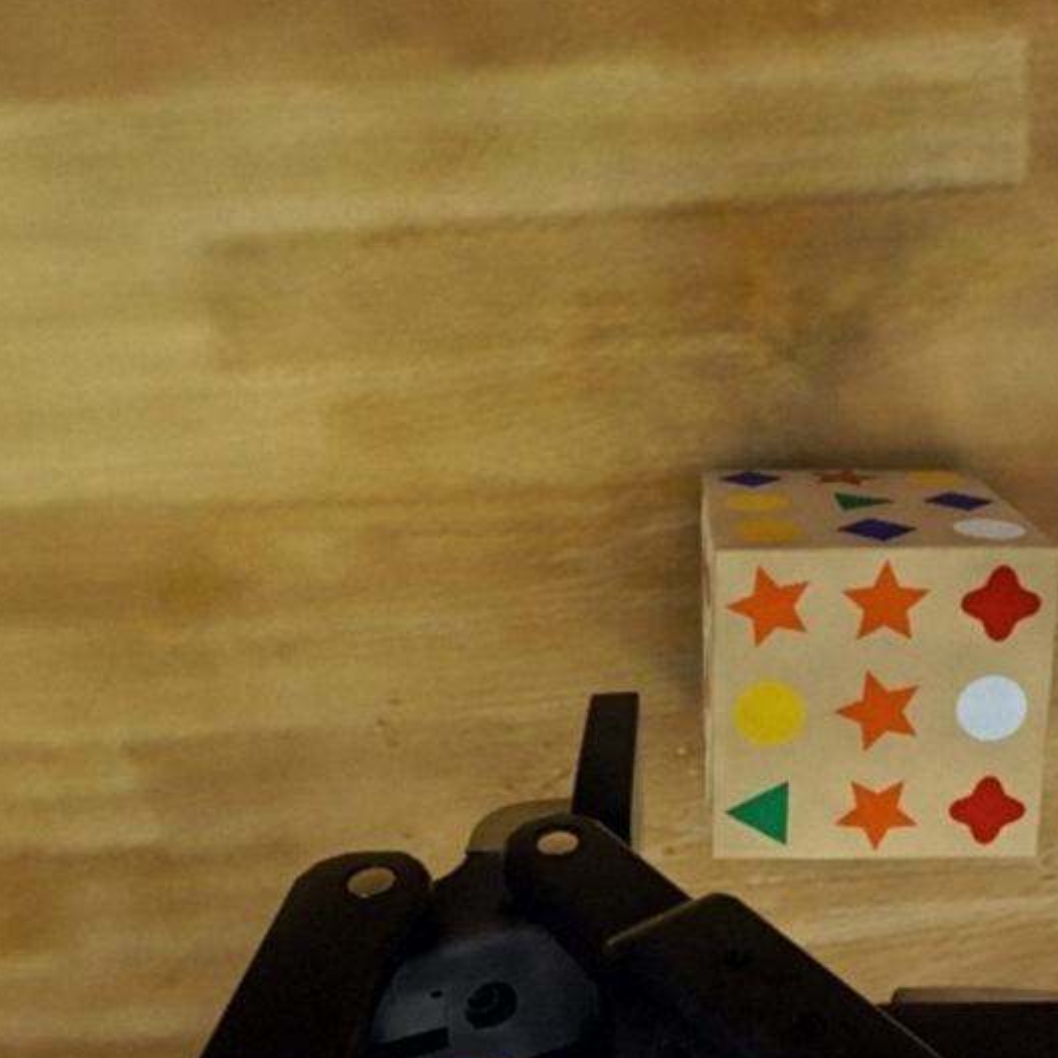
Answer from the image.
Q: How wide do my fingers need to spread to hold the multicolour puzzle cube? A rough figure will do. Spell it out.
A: six centimetres
